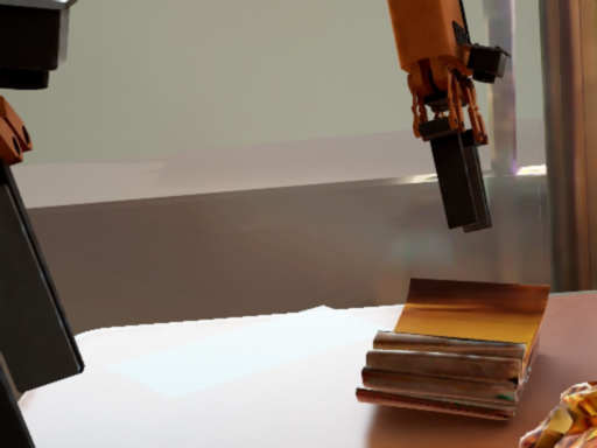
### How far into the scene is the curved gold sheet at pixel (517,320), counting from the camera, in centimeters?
Estimated at 97.9 centimetres.

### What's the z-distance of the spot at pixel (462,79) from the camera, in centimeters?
Maybe 102.5 centimetres.

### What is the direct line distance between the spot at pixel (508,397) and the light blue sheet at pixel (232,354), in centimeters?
They're about 27.1 centimetres apart.

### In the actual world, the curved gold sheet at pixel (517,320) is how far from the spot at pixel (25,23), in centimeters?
They're about 68.9 centimetres apart.

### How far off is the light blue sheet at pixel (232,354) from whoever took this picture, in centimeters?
Maybe 108.2 centimetres.

